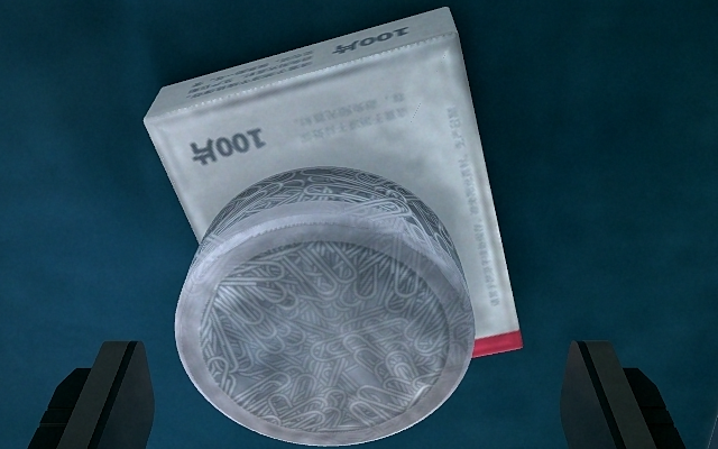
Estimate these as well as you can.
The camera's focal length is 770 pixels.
**How far past the fingertips, in the pointing direction, is the small round container at pixel (381, 186)? I need it in mm. Tell me briefly.**
14 millimetres along the approach axis.

**Is point (623, 36) left or right of the gripper, and by how much? I need it in mm. Tell me briefly.**
58 millimetres right, roughly.

**Is the closest approach of the TCP's axis to the small round container at pixel (381, 186) within 20 millimetres?**
No

**Please find the distance between point (586, 121) and the gripper's fingertips. I need it in mm. Tell me briefly.**
Distance is 75 millimetres.

**Check whether point (674, 283) lies right of the TCP.**
Yes

**I need the approach-axis distance from the fingertips to point (623, 36). I need it in mm. Tell me briefly.**
Looks like 39 millimetres.

